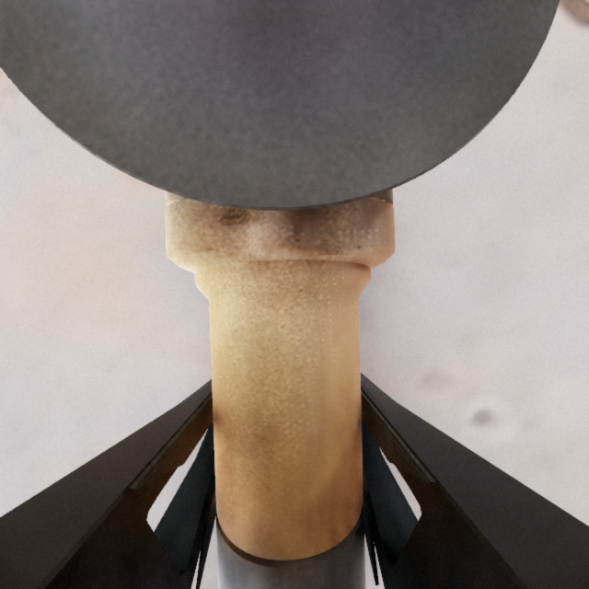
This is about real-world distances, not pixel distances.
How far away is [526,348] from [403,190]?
12.0 centimetres

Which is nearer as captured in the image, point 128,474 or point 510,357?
point 128,474

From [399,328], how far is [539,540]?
3.80 inches

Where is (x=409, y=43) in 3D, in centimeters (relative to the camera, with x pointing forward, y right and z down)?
(3.3, 1.9, -4.2)

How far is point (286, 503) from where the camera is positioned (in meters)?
0.051

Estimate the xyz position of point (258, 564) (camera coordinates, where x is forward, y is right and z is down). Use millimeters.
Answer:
(52, -10, 73)

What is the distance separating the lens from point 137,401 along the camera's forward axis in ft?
0.403

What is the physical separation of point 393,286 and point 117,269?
178 millimetres

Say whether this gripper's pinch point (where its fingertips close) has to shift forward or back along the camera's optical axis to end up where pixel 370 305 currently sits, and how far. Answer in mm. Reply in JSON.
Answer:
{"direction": "forward", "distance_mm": 23}

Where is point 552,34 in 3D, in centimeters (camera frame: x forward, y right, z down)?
(12.3, 16.4, -16.5)

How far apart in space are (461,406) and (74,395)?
0.792 ft

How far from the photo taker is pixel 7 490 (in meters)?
0.124

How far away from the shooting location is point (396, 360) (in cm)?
11.8

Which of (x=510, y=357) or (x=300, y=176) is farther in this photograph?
(x=510, y=357)

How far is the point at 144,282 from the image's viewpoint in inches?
4.97

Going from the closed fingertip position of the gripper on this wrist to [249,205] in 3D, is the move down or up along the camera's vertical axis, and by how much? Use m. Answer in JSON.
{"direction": "up", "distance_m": 0.054}

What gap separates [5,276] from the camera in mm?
130

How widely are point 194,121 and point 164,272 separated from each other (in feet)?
0.387

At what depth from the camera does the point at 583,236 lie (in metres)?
0.117

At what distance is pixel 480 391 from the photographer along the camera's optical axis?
115 millimetres

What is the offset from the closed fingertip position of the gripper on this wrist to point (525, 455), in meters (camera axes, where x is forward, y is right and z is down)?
(0.016, 0.138, 0.053)

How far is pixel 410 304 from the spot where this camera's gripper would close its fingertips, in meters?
0.085

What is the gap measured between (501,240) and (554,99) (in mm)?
96

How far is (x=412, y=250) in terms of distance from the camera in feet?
0.396
